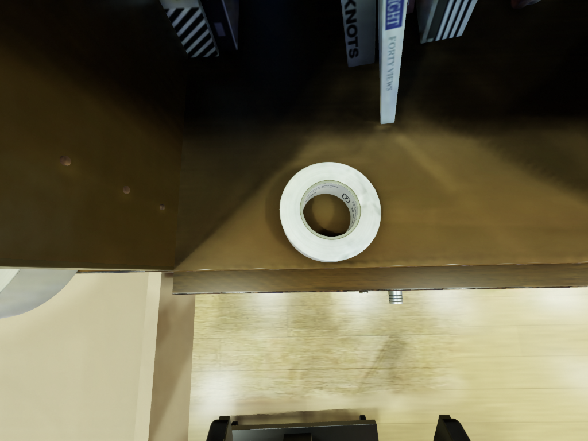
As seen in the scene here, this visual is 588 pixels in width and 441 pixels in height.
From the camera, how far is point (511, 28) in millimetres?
196

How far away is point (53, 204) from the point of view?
0.282 feet

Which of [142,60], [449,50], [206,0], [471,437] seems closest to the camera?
[142,60]

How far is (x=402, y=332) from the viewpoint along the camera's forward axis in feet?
3.83

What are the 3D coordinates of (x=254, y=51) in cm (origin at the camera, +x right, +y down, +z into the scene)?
(-3.0, -12.9, 19.8)

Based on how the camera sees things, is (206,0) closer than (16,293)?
No

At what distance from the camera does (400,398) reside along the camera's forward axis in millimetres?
1115

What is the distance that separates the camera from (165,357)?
22.2 centimetres

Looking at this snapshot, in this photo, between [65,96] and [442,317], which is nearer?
[65,96]

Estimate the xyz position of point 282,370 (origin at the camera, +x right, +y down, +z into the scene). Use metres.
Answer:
(-0.050, 0.666, 1.150)

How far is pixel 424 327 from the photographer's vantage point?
1.17 metres

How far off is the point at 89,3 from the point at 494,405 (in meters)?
1.62

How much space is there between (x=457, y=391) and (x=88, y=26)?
1516mm

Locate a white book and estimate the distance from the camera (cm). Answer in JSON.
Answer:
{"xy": [393, 24], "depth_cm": 11.0}

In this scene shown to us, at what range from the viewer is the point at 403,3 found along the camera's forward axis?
0.10 metres

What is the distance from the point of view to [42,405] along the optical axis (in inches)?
10.46

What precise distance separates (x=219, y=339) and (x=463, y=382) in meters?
1.09

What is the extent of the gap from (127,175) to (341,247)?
115 mm
